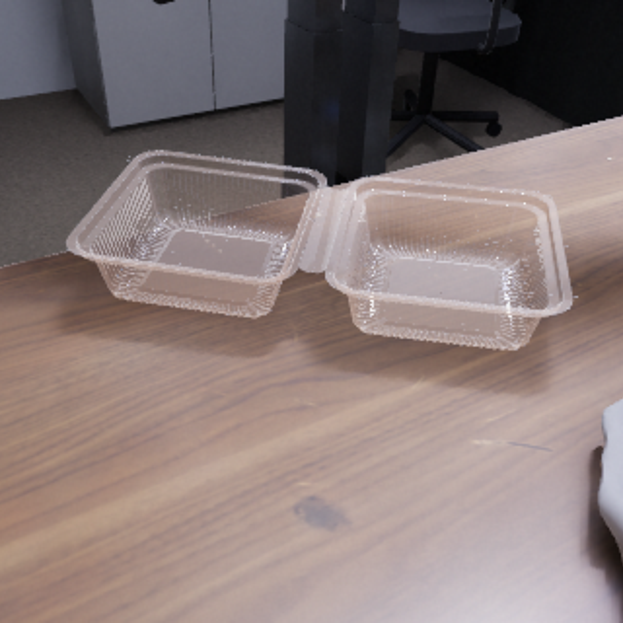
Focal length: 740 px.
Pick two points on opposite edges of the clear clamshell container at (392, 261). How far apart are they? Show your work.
Real size ≈ 28.7 cm
Opposite edges: (79, 222), (568, 275)
Apparent size = √((568 − 79)² + (275 − 222)²) = 492 px
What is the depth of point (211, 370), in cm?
40.1
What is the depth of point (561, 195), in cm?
57.8
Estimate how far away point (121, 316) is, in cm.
43.6
